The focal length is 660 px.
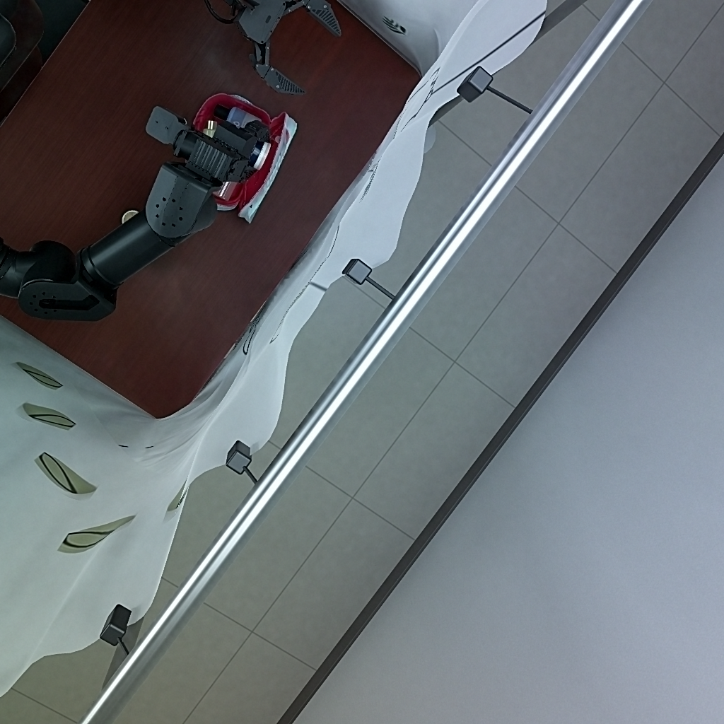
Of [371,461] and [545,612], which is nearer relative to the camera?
[545,612]

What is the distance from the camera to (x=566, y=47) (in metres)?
2.213

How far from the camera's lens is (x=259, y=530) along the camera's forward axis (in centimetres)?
230.6

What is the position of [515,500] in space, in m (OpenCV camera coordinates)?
(0.469, 0.424, 2.020)

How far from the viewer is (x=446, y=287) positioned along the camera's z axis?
7.463 ft

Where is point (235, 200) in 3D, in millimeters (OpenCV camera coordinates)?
(-268, -343, 1406)

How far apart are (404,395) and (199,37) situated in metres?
1.324

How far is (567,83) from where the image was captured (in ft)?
1.387

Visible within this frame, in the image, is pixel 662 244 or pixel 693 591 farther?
pixel 662 244

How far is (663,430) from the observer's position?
165.0 cm

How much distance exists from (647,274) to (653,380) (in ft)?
1.750

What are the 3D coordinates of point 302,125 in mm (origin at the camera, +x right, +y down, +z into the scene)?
(-128, -506, 1416)

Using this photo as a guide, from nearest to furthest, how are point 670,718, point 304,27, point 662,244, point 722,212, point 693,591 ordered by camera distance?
point 670,718
point 693,591
point 304,27
point 722,212
point 662,244

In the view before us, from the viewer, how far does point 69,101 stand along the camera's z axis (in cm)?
134.3

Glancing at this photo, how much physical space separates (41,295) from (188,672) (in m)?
1.791

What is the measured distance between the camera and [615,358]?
2.042 m

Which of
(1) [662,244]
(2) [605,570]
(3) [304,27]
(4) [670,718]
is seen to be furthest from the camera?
(1) [662,244]

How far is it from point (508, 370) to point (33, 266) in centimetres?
168.1

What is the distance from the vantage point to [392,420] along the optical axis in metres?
2.317

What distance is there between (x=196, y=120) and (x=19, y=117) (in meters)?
0.352

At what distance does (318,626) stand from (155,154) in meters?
1.738

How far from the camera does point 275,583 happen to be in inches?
92.26

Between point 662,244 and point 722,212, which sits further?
point 662,244
